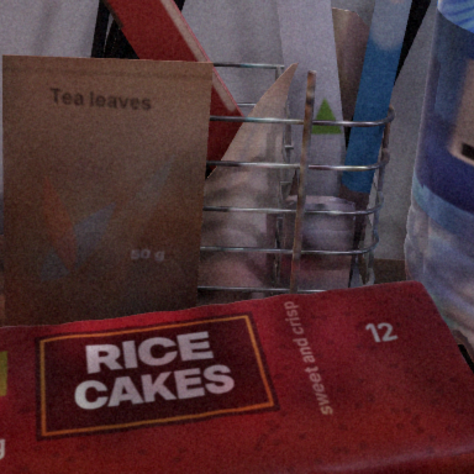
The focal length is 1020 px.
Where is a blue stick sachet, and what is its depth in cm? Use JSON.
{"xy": [379, 49], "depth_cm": 47.7}
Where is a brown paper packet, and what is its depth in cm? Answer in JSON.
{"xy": [103, 253], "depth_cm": 47.3}
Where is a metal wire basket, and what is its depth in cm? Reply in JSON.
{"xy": [266, 120], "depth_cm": 46.5}
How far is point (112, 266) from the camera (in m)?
0.48
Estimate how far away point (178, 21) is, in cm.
46.2
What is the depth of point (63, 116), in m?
0.45
